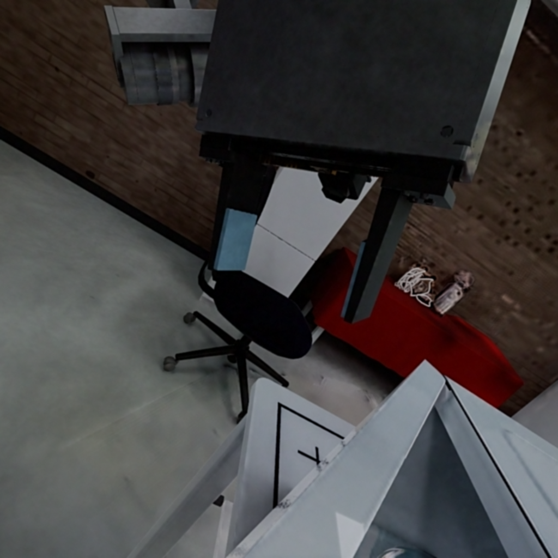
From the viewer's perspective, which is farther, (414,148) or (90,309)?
(90,309)

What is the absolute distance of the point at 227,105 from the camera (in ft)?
0.647

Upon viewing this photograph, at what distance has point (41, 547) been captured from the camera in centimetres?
88.4

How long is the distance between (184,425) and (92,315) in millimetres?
661

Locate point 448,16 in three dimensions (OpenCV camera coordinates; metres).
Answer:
(0.067, -0.104, 0.139)

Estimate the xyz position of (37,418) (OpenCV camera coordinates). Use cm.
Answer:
(-77.3, 44.7, 112.0)

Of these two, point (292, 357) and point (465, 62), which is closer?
point (465, 62)

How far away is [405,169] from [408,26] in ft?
0.192

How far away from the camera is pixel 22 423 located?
42.70 inches

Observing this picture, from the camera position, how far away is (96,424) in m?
1.215

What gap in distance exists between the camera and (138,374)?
4.887 ft

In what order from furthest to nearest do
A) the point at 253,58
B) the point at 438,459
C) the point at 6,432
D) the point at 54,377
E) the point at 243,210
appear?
the point at 54,377 > the point at 6,432 > the point at 438,459 > the point at 243,210 > the point at 253,58

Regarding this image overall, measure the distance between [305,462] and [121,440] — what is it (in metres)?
0.952

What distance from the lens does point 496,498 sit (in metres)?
0.268

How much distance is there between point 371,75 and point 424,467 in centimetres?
42.4

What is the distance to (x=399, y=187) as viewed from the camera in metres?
0.153

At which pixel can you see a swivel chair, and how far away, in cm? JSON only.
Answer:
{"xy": [248, 294], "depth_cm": 162.6}

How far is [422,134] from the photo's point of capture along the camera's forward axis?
0.145m
